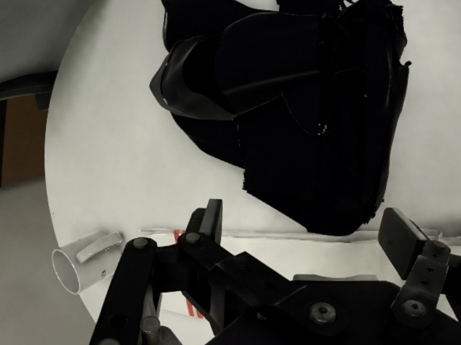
<question>Tell me whether the white mug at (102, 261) sits left of the fingers.
(A) No
(B) Yes</question>
<answer>B</answer>
<question>For this frame, decide whether the end effector is aligned with the surface at (297, 205) to within 1 inch.
(A) Yes
(B) No</question>
<answer>B</answer>
<question>How should I move, left or right, to get my gripper in line with the surface at (162, 225)?
(A) left
(B) right</question>
<answer>A</answer>
<question>Say whether the surface at (182, 222) is less than 4.3 inches from the pincer tips.
(A) No
(B) Yes</question>
<answer>A</answer>
<question>Teleop check — nudging the hand 20 inches forward, would it still be short of the white mug?
(A) No
(B) Yes</question>
<answer>A</answer>
